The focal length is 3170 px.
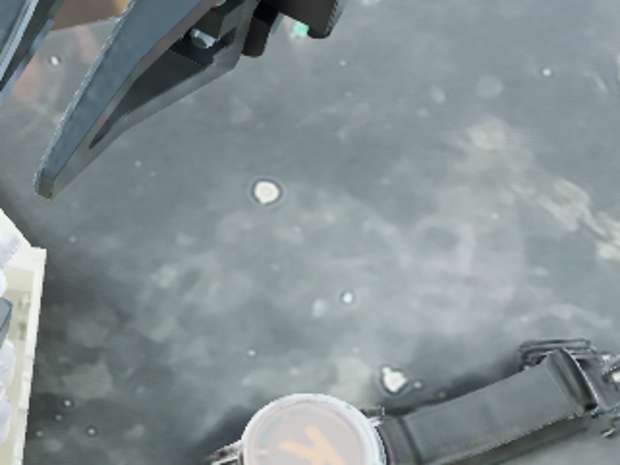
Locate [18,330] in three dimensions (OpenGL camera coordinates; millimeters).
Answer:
(-84, -28, -914)

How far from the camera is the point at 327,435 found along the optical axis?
91.6 cm

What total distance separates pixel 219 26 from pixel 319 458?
186 mm

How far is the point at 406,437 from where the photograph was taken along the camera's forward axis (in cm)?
92.3

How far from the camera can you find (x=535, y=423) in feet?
3.055

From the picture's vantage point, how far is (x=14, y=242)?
2.389ft

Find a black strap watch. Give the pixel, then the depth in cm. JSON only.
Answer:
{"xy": [319, 438], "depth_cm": 91.5}

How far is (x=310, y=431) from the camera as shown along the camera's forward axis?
916 mm

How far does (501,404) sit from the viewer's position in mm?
933

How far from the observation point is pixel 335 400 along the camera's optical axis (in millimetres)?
922

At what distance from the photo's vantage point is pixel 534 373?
939mm

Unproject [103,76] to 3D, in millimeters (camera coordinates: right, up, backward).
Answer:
(-48, 37, -739)
